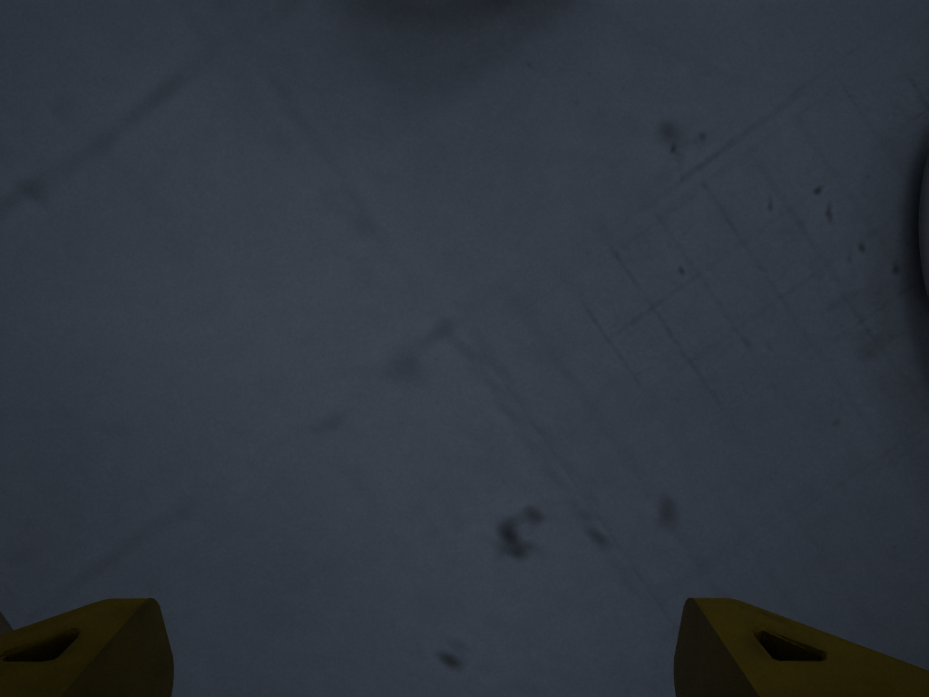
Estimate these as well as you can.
Prompt: The spot at column 576, row 4 sits on which side of the fingers, left or right?
Response: right

Prompt: The spot at column 527, row 160 sits on which side of the fingers, left or right?
Response: right

Prompt: The spot at column 559, row 634 sits on which side of the fingers, left or right?
Response: right

Prompt: What's the forward offset of the spot at column 559, row 634 from the fingertips along the tool axis? In centimeters, please. A rough figure will do.
Response: 15

Prompt: As seen by the hand camera, should the hand move up or down to line up on the spot at column 559, row 634?
Response: down

Prompt: Quick check: fingertips to the spot at column 576, row 4, along the approach axis, how far? In centimeters, please. A rough figure will do.
Response: 26

